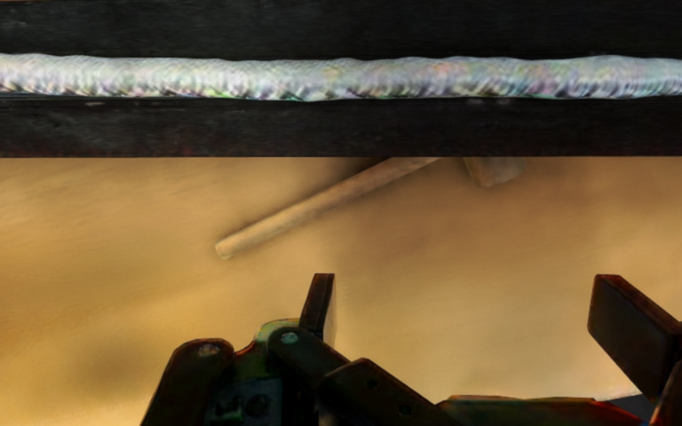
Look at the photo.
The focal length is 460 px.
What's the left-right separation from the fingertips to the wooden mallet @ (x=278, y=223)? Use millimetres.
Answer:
82 millimeters left
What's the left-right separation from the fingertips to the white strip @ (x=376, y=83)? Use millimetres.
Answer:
29 millimeters left
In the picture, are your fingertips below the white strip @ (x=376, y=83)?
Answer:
yes
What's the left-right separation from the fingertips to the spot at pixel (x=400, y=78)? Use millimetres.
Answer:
19 millimeters left
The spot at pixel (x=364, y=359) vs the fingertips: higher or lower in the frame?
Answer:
lower
